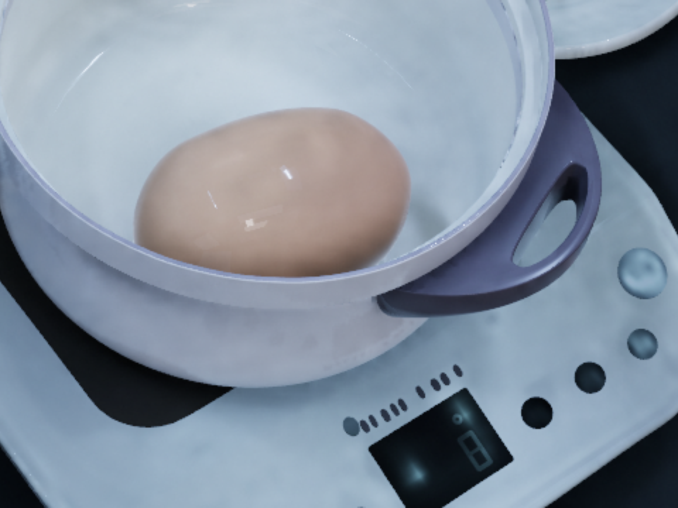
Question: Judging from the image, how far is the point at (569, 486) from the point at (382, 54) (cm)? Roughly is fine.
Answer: 11 cm

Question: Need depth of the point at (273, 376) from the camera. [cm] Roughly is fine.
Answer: 55 cm

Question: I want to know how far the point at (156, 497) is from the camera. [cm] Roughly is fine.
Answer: 55 cm

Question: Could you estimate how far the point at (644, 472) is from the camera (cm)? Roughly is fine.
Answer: 60 cm

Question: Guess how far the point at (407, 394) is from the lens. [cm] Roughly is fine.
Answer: 57 cm

